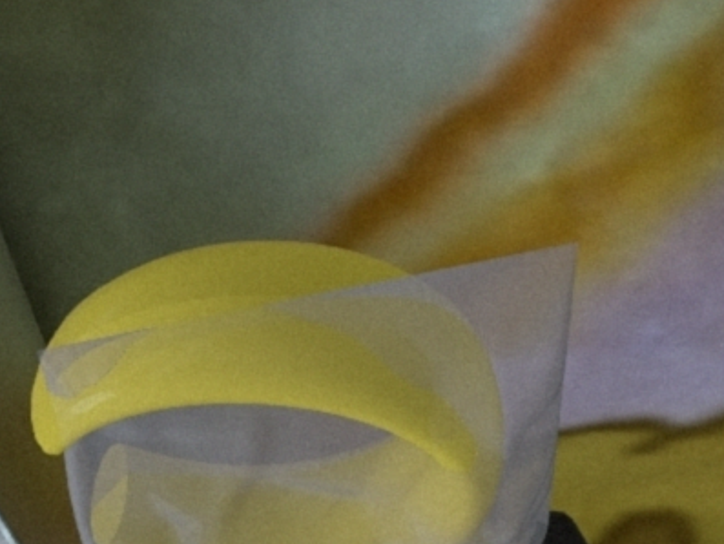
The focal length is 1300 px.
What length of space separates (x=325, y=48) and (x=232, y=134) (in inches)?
0.84

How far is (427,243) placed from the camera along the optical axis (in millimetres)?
200

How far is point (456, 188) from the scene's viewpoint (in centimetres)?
18.9

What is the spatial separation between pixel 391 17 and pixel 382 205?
0.038 m

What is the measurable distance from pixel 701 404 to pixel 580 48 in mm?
96

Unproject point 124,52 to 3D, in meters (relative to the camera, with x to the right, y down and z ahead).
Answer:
(-0.030, -0.028, 0.165)

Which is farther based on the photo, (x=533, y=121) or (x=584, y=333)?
(x=584, y=333)

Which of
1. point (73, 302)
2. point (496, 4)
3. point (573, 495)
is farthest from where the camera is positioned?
point (573, 495)

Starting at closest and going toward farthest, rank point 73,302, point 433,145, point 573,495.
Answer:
point 433,145 < point 73,302 < point 573,495

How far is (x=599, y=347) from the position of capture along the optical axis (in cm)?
22.0

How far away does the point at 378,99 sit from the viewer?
0.569 feet

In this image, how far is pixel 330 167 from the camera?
0.609 ft

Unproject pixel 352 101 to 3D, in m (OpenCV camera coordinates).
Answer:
(-0.001, -0.023, 0.174)

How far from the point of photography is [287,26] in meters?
0.162

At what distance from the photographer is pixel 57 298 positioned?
21.1cm

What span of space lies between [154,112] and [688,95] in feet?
0.233

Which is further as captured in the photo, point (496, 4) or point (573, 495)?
point (573, 495)

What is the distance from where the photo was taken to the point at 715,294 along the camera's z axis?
209mm

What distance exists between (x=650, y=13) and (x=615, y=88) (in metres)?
0.013

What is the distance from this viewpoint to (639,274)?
8.04 inches

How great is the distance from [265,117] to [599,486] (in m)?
0.140

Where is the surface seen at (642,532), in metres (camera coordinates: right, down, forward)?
(0.064, 0.059, 0.298)

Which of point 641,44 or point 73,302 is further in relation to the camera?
point 73,302
